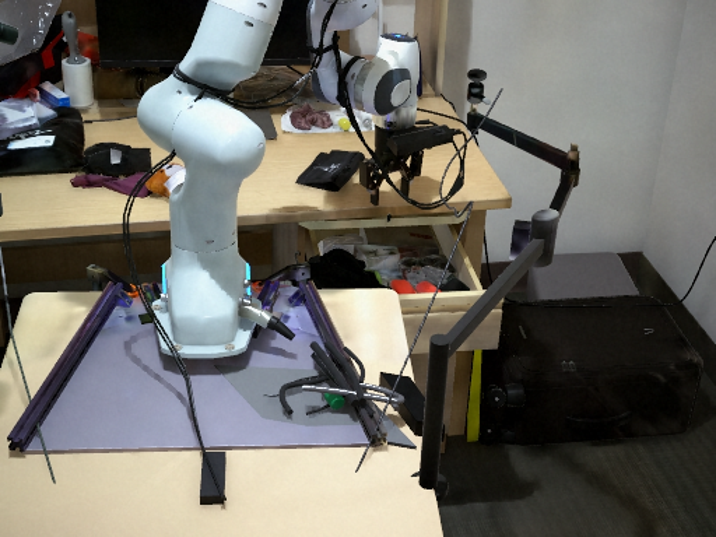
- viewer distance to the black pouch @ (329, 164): 2.67 m
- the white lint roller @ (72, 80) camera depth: 2.82 m
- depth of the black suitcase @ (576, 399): 2.99 m
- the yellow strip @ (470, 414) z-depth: 3.02 m
